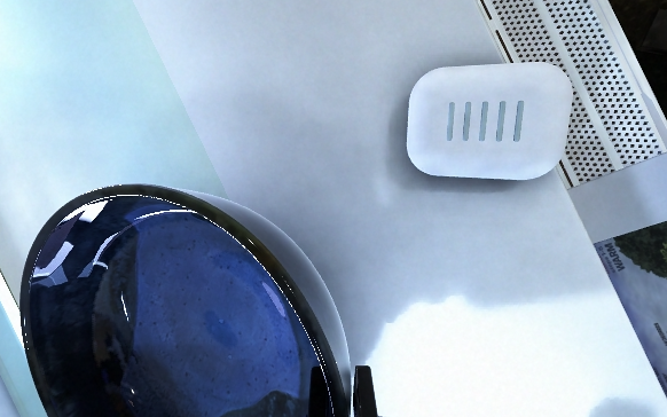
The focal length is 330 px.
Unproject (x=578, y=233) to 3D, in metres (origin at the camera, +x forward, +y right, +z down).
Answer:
(0.141, 0.105, 0.011)

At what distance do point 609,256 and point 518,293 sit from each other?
7.52 inches

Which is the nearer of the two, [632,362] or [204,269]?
[632,362]

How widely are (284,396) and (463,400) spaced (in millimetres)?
99

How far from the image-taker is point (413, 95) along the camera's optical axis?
0.454ft

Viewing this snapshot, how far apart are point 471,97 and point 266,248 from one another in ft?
0.318

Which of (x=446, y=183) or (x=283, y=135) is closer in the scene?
(x=446, y=183)

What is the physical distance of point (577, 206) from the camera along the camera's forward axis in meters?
0.280

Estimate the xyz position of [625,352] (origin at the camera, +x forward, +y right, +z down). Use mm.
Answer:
(143, 127, 62)

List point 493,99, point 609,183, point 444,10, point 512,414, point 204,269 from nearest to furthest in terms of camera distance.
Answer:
point 493,99 < point 444,10 < point 512,414 < point 204,269 < point 609,183

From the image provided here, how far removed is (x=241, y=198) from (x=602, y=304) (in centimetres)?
18.9

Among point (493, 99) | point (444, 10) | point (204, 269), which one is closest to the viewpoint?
point (493, 99)

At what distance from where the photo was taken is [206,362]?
0.716ft

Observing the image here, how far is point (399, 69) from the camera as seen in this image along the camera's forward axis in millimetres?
155

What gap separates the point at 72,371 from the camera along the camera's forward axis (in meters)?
0.201

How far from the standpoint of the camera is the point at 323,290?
146mm

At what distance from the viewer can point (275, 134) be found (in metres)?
0.185

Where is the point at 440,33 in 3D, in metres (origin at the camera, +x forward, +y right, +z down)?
(0.146, 0.048, -0.078)

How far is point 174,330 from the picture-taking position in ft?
0.722

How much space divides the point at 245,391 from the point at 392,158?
0.168m

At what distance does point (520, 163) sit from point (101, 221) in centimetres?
19.9

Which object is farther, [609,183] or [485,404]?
[609,183]

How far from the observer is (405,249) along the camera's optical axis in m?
0.170
